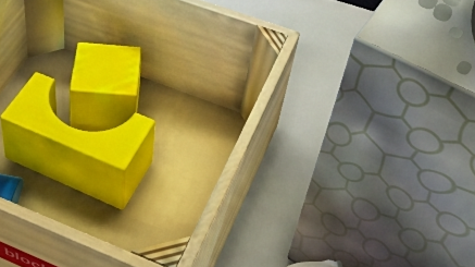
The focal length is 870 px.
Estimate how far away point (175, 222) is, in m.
0.374
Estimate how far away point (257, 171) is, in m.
0.400
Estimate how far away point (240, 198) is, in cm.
37.2
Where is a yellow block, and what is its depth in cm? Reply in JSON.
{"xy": [88, 162], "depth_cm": 36.3}
